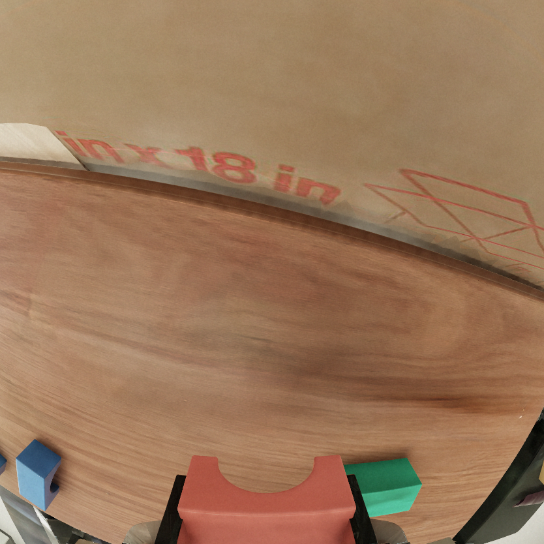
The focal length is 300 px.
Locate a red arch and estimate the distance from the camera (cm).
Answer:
(212,498), 8.1 cm

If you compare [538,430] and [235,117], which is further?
[538,430]

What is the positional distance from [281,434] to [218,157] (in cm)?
15.8

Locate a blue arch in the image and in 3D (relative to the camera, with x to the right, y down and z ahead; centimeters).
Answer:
(38,458), at (-17.8, 14.4, 15.0)

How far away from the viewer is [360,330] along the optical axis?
0.508ft

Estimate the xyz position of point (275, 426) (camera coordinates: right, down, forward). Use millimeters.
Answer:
(3, 92, 163)

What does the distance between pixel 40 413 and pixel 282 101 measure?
0.821 ft

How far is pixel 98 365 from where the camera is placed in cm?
15.5

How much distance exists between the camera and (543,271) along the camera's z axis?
147 mm

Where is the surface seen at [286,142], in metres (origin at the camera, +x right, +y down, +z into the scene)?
(0.006, -0.049, 0.107)

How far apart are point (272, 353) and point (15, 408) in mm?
215

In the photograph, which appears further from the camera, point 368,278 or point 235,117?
point 368,278

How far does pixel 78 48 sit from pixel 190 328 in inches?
5.35

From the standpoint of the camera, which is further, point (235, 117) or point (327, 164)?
point (327, 164)

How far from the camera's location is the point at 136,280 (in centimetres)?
14.9

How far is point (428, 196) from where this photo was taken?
118 mm

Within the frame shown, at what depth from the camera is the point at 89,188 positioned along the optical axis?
141mm

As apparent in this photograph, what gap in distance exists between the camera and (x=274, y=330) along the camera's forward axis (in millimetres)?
154

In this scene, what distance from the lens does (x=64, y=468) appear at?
16.9 centimetres
